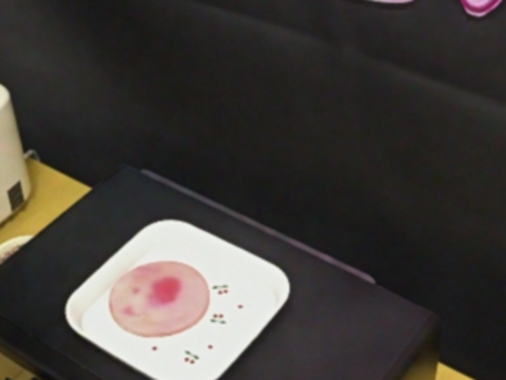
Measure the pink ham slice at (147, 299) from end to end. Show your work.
True size ~ 8.3 cm
Opposite edges: (108, 299), (209, 299)
Size in the image = 209 - 108 = 101 px
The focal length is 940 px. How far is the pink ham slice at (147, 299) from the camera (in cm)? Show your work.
Distance from the camera = focal length * true size / size in the image = 940 * 8.3 / 101 = 77.2 cm
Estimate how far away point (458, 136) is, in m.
0.938
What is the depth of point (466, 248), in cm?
104.7
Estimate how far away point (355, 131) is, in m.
1.018
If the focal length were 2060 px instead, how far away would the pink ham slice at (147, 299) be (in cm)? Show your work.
Distance from the camera = focal length * true size / size in the image = 2060 * 8.3 / 101 = 169.3 cm
